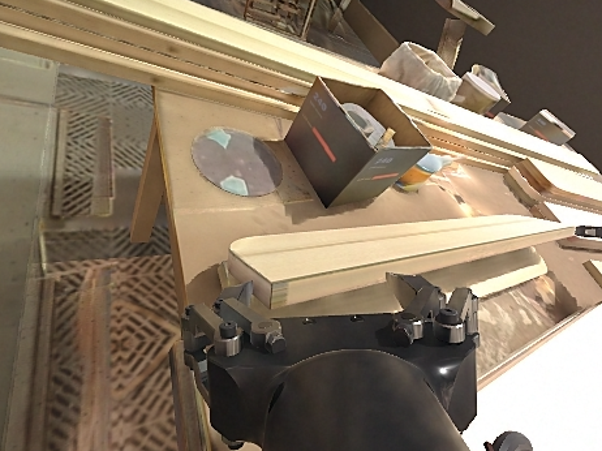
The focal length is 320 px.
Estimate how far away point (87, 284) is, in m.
0.906
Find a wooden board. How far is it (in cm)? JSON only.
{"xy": [297, 276], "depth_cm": 21.6}
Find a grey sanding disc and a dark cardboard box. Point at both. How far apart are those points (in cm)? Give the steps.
Grey sanding disc: pixel (258, 170), depth: about 41.4 cm
Dark cardboard box: pixel (323, 163), depth: about 42.0 cm
Difference across the image: about 8.5 cm
Depth difference = 42.0 - 41.4 = 0.6 cm
Total distance = sqrt(difference across the image^2 + depth difference^2) = sqrt(8.5^2 + 0.6^2) = 8.5 cm
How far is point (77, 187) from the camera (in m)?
1.082
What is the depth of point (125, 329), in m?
0.880
